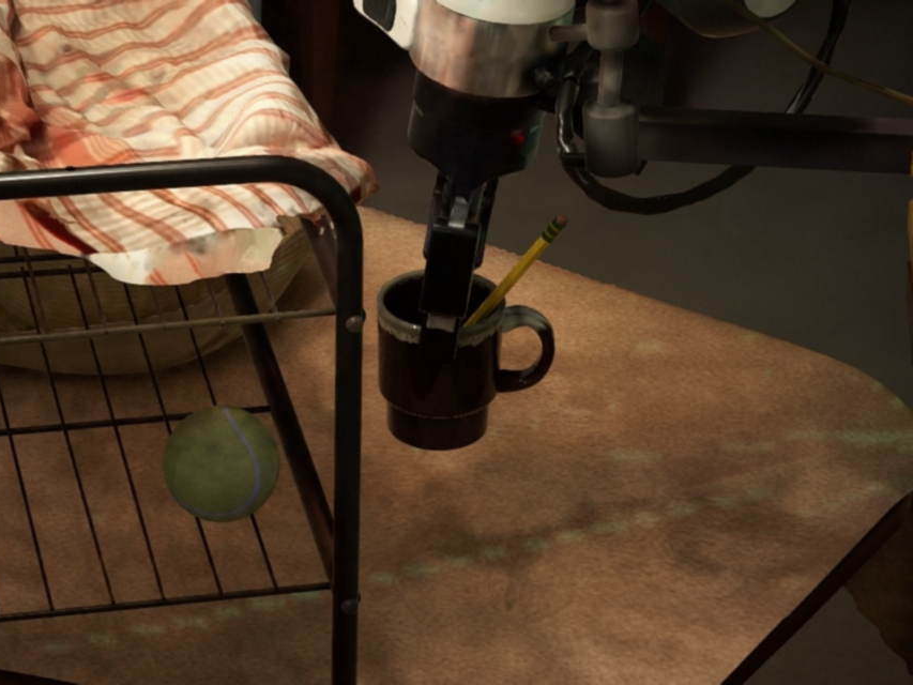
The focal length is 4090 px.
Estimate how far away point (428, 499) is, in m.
2.545
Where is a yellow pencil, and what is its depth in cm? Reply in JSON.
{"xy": [502, 290], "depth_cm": 237.6}
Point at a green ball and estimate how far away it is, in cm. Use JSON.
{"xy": [233, 481], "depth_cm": 222.4}
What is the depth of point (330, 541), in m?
2.233
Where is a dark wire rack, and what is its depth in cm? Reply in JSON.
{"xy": [344, 295], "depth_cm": 209.6}
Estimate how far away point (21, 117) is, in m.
2.243
